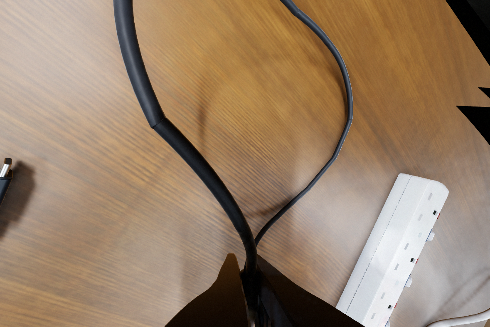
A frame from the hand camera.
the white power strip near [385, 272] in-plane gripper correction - right by 14.6cm, then down by 6.9cm
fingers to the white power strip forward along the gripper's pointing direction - 8.2cm
